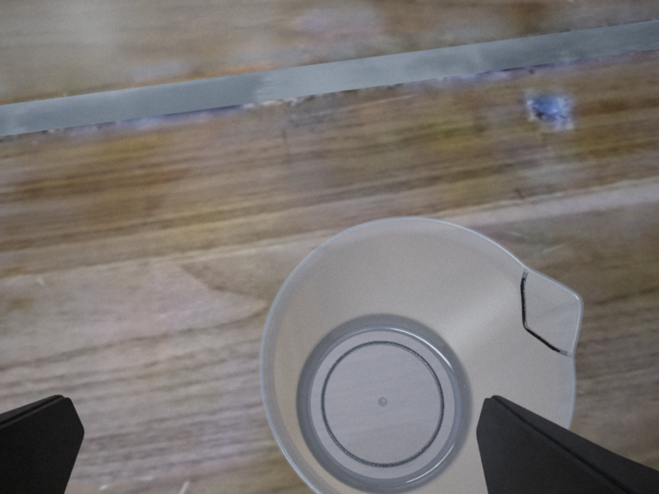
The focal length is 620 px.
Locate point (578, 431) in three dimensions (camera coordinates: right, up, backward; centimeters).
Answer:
(9.5, -7.1, -23.5)

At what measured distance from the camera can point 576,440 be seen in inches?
3.17

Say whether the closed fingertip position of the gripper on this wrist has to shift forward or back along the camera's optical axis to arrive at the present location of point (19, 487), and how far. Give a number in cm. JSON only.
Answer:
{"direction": "back", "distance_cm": 2.1}

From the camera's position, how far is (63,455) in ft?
0.355

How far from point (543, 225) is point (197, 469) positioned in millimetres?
172

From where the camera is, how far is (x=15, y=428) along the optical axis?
0.092m

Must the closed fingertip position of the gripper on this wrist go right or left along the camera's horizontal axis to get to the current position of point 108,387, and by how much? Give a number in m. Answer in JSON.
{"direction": "left", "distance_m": 0.077}

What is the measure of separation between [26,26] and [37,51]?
0.65 inches

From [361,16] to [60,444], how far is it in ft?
0.825

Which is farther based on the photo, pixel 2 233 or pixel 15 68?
pixel 15 68

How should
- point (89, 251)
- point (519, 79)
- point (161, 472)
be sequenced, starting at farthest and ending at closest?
1. point (519, 79)
2. point (89, 251)
3. point (161, 472)

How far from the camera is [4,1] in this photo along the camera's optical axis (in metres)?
0.303

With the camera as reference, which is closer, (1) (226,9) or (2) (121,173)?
(2) (121,173)

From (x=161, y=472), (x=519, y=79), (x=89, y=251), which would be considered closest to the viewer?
(x=161, y=472)

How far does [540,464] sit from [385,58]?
0.241 metres

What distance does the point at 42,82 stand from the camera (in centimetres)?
28.7

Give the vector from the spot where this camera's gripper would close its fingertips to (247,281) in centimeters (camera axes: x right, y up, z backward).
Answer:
(-2.5, 1.6, -14.1)

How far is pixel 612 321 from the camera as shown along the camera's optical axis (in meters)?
0.250

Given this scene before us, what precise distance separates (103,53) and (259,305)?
14.6 centimetres

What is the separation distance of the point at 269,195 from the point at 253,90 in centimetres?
5.5

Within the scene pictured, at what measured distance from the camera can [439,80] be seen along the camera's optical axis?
11.37 inches

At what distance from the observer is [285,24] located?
29.9cm

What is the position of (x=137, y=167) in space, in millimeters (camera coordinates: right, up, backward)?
(-85, 35, -272)

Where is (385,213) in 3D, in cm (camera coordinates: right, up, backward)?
(2.4, 1.5, -26.6)

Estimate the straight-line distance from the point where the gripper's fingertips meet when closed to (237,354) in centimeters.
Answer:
13.4

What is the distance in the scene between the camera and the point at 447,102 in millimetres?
285

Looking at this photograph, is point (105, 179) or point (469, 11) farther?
point (469, 11)
